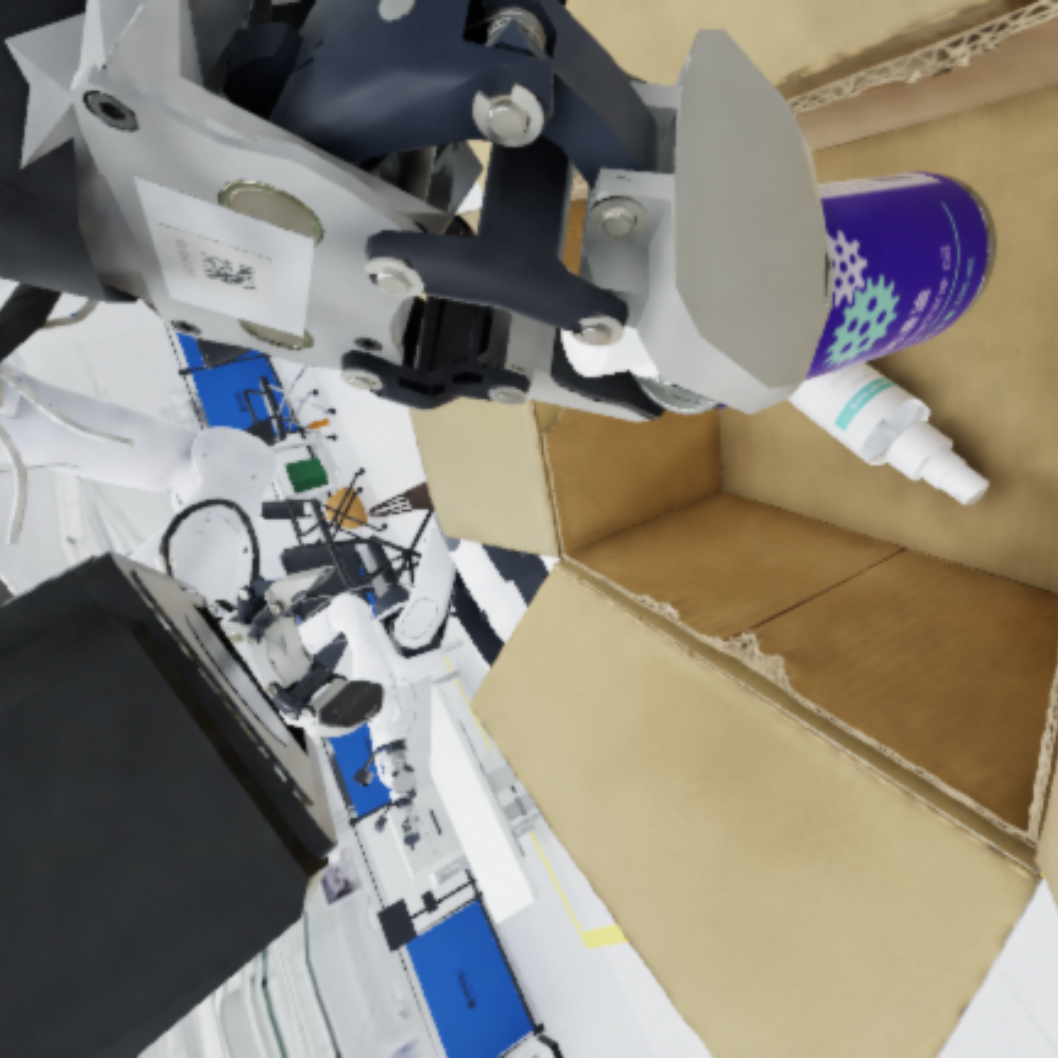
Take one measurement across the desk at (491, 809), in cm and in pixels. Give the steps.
Physical size ~ 58.2 cm
Edge pixels: (436, 683), (531, 900)
Size in the image = sqrt((531 - 436)**2 + (900 - 683)**2) = 237 px
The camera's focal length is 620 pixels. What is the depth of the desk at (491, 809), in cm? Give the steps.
Distance = focal length * physical size / size in the image = 620 * 58.2 / 237 = 152.3 cm
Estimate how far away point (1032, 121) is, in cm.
25.8
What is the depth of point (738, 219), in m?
0.102
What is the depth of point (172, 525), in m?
0.506
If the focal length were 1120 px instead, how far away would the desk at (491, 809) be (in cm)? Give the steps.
Distance = focal length * physical size / size in the image = 1120 * 58.2 / 237 = 275.0 cm
